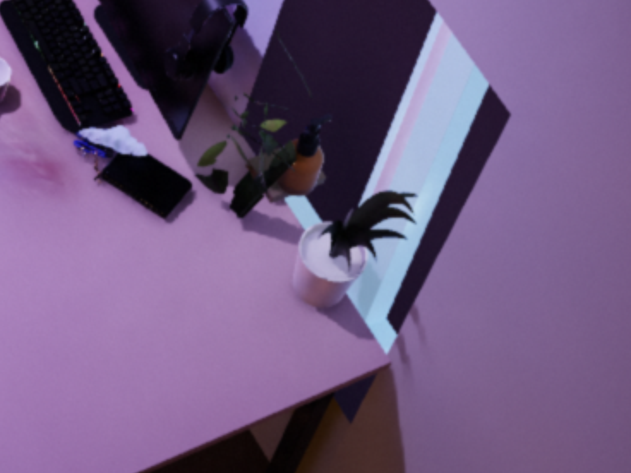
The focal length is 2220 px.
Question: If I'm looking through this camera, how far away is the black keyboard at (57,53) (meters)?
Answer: 4.62 meters

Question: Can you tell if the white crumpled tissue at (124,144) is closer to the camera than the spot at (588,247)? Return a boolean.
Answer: false

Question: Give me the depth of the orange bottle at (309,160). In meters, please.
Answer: 4.50 meters

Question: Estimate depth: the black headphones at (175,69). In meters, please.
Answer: 4.33 meters

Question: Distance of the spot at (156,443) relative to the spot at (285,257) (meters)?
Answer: 0.52 meters

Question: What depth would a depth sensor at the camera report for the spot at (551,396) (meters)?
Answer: 3.97 meters

